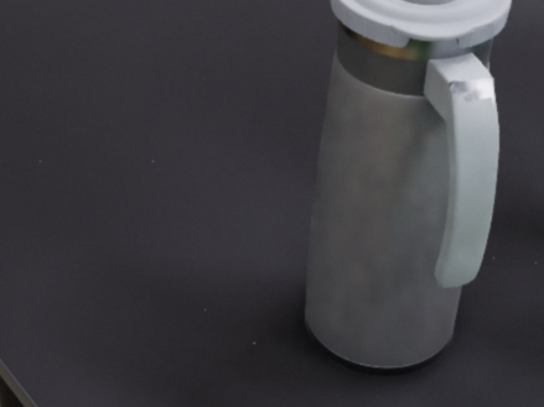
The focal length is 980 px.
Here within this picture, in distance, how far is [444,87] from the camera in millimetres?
442

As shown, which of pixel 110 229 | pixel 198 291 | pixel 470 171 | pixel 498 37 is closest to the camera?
pixel 470 171

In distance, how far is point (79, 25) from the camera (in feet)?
2.949

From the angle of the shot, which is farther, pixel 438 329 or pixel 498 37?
pixel 498 37

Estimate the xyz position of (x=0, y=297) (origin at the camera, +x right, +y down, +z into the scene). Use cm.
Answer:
(-17.3, 6.0, 63.1)

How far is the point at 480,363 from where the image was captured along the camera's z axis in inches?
23.33

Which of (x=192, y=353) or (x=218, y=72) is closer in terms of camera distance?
(x=192, y=353)

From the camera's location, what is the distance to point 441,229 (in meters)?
0.517

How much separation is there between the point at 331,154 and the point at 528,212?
9.78 inches

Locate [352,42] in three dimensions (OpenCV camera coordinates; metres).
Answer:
(0.039, -0.077, 0.468)

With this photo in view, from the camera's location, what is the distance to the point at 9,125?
77.7 centimetres

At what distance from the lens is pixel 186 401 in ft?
1.863

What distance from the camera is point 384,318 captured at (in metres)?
0.551

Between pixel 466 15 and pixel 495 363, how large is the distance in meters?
0.240

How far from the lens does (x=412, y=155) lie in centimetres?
48.4

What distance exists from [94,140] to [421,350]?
32.4 cm

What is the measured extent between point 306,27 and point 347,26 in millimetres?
452
